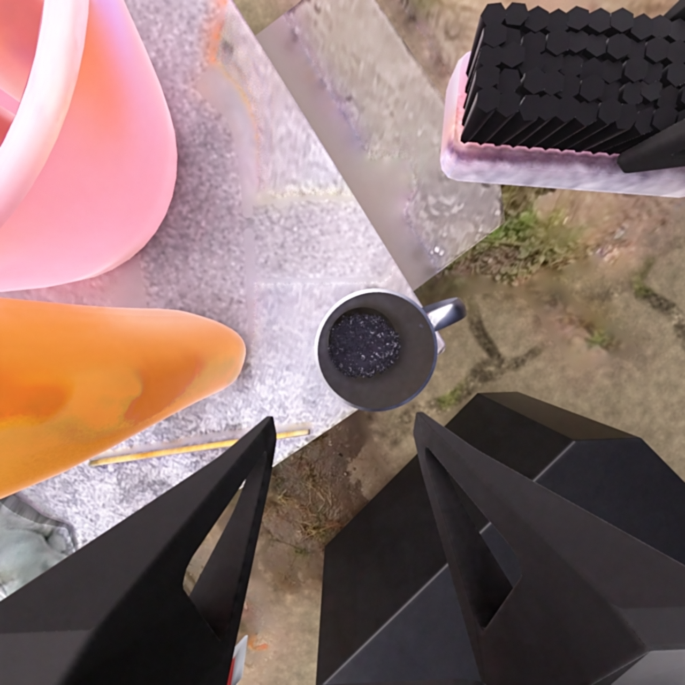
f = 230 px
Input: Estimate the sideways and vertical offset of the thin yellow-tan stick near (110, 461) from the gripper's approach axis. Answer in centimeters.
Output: To center the thin yellow-tan stick near (110, 461) on the tool axis, the gripper moves 24.4 centimeters to the left and 13.8 centimeters down.
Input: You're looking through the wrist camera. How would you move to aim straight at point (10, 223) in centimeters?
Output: The move is 17.2 centimeters to the left and 8.4 centimeters up.
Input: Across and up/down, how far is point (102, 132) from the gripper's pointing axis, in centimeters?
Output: To center point (102, 132) on the tool axis, the gripper moves 13.9 centimeters to the left and 13.2 centimeters up.
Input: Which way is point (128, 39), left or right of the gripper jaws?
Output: Point (128, 39)? left.
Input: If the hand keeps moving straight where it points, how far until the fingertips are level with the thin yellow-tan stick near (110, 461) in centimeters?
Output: 9.2 centimeters from the fingertips.
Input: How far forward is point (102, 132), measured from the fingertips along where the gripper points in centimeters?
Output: Estimated 9.8 centimeters.
